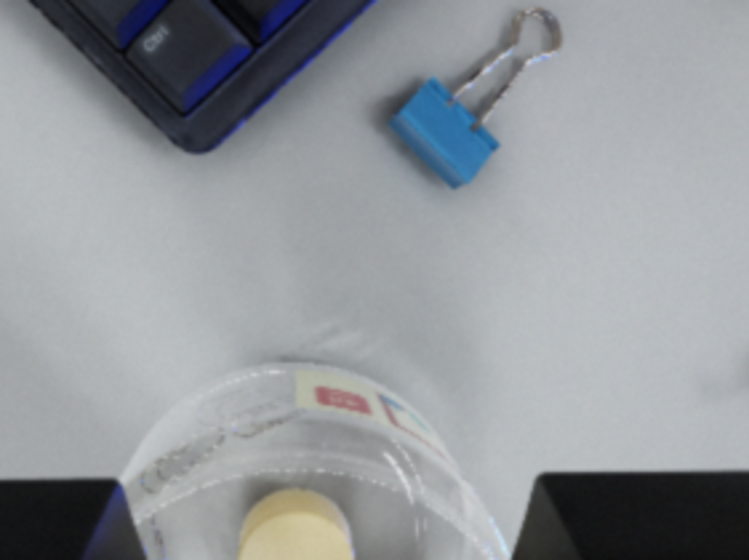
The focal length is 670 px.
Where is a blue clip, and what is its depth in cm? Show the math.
Pixel: (451, 148)
Endpoints: (421, 158), (557, 21)
Size in the image = sqrt((557 - 421)^2 + (158 - 21)^2) = 193 px
Actual size: about 5.0 cm
Distance from the camera = focal length * actual size / size in the image = 670 * 5.0 / 193 = 17.4 cm
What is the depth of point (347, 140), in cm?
18.2
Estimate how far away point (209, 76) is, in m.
0.157
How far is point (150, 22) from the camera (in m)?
0.157
